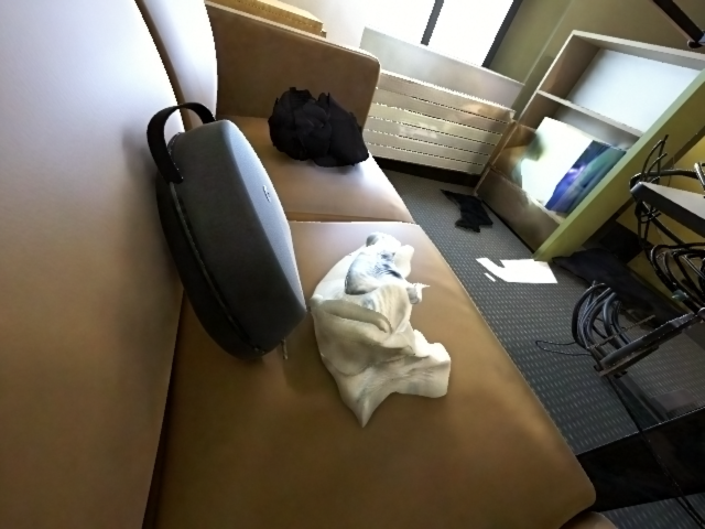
Q1. need distance the off-white cloth at (402, 357) to the dark grey case at (239, 208)
(in centimeters) Digits only.
A1. 23.4

Q2. What is the distance between the camera and the off-white cloth at (402, 357) (centimeters)? Digits only.
A2. 33.1

Q3. What's the z-distance of the point at (415, 397) from the camera (centimeters)? Digits only.
A3. 37.0

Q4. At what distance from the camera does the dark grey case at (239, 208) appear (centimeters)? Digits only.
A4. 26.0

Q5. Depth estimate for the point at (7, 100), please. (in centimeters) Digits only.
A5. 13.1

Q6. Of the point at (247, 119) and the point at (421, 393), is the latter farther from the camera?
A6. No.

